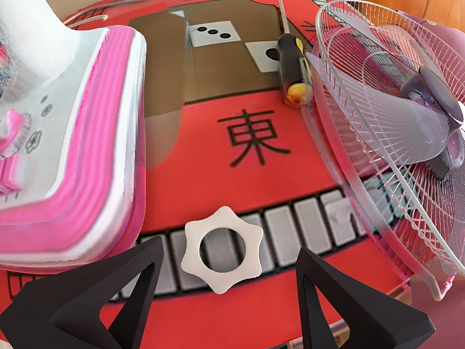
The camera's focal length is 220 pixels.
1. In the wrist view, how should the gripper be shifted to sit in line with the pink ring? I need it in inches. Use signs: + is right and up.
3.7, 0.9
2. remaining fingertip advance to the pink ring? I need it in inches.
2.2
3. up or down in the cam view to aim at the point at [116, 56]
up
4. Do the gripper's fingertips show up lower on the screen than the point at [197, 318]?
no
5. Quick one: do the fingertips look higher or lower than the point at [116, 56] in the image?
lower
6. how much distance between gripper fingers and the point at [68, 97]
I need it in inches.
6.7
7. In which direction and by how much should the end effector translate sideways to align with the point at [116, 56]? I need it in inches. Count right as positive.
-4.7
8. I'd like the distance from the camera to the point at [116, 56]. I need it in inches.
6.7
